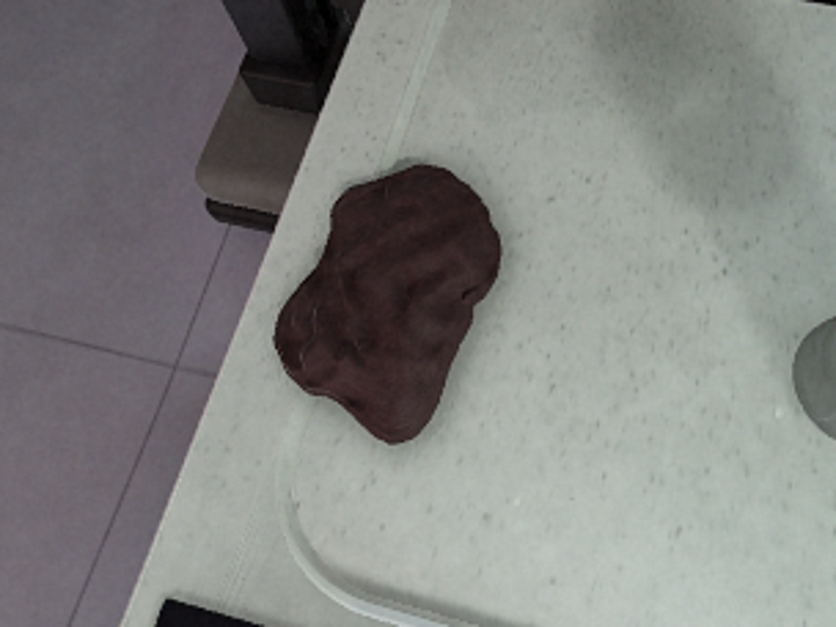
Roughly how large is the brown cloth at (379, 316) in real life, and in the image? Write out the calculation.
Actual size ≈ 13.2 cm
Endpoints: (337, 401), (451, 173)
Size in the image = sqrt((451 - 337)^2 + (401 - 173)^2) = 255 px
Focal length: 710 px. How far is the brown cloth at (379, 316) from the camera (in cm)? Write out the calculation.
Depth = focal length * actual size / size in the image = 710 * 13.2 / 255 = 36.8 cm
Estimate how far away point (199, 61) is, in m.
1.449
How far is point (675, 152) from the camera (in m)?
0.397
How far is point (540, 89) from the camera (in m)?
0.417
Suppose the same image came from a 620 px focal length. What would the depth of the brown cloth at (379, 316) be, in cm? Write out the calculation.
Depth = focal length * actual size / size in the image = 620 * 13.2 / 255 = 32.1 cm
